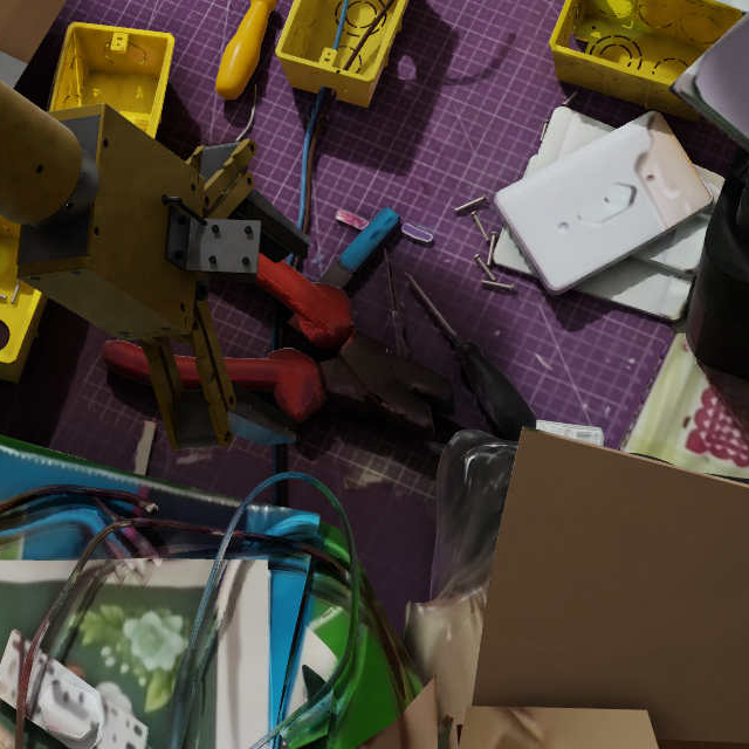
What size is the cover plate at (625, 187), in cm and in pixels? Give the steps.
Actual size ≈ 11.8 cm
Opposite edges: (520, 248), (686, 154)
Size in the image = √((686 − 520)² + (248 − 154)²) = 191 px
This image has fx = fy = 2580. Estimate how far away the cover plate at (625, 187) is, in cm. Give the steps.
Distance = focal length × actual size / size in the image = 2580 × 11.8 / 191 = 159.4 cm
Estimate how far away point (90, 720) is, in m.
1.369
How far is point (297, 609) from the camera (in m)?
1.413
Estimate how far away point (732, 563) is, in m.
1.262
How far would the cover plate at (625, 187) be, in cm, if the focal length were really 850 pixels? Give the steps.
Distance = focal length × actual size / size in the image = 850 × 11.8 / 191 = 52.5 cm
